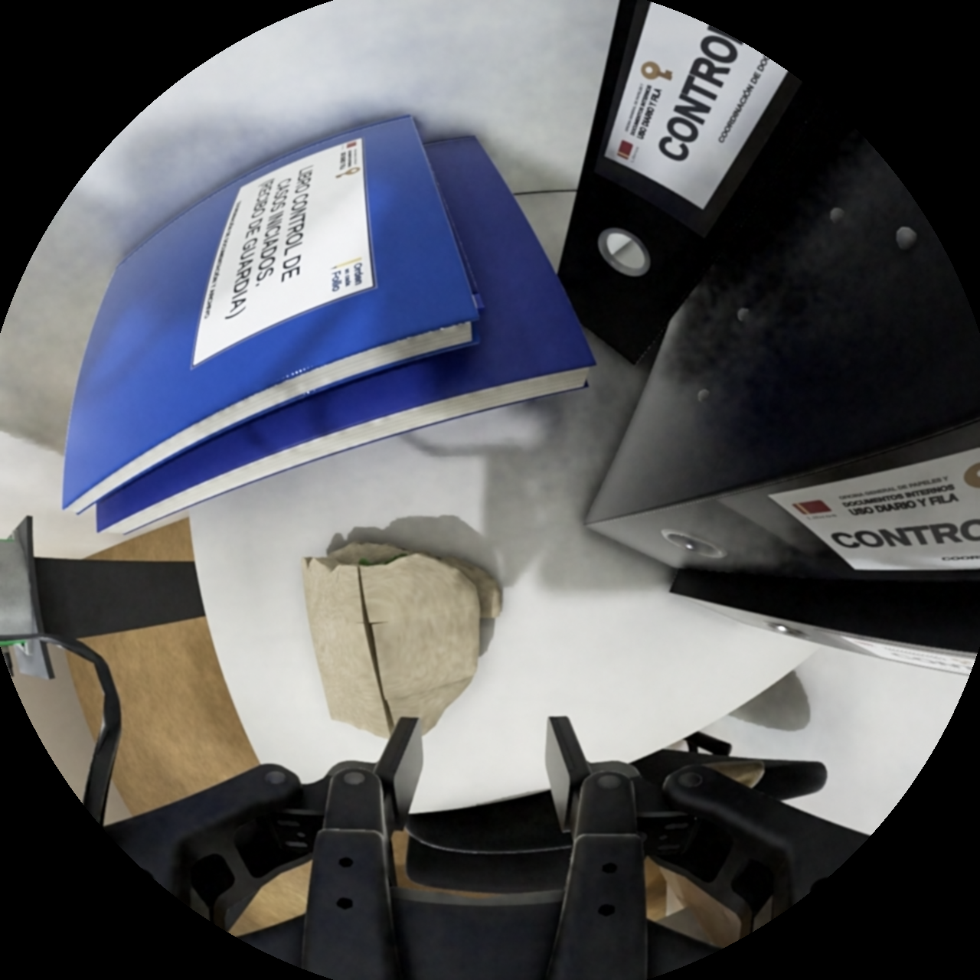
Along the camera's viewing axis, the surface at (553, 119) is 18 centimetres out.
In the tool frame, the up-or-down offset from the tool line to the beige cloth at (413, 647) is 2 centimetres up.
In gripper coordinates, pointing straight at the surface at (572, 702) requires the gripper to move down.
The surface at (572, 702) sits 12 centimetres from the gripper's fingertips.
